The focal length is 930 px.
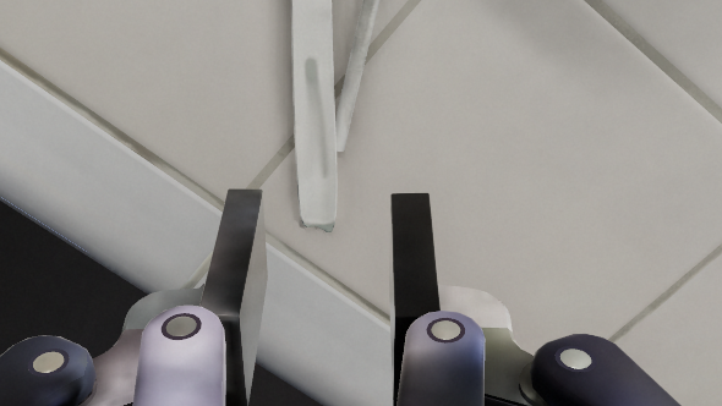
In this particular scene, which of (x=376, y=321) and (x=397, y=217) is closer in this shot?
(x=397, y=217)

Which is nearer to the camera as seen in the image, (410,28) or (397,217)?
(397,217)

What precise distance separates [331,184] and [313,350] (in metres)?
0.058

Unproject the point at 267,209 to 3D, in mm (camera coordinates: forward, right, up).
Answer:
(256, -26, -2)

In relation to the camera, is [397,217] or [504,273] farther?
[504,273]

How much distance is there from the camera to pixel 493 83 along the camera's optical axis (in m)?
0.237

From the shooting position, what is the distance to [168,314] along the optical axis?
0.467 feet

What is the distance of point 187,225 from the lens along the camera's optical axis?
10.20 inches

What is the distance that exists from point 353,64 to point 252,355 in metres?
0.092

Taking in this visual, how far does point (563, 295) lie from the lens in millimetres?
267

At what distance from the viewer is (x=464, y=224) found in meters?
0.257

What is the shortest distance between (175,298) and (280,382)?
1.333 metres

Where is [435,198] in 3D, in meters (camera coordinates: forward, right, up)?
(0.253, 0.020, 0.001)

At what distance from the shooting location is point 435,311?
149 millimetres

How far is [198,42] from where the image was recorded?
233 mm

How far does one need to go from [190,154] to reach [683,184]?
0.432 ft

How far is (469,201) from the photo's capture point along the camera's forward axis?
0.831 feet

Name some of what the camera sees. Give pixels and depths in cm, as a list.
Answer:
- white stirrer (345, 116): 23.8 cm
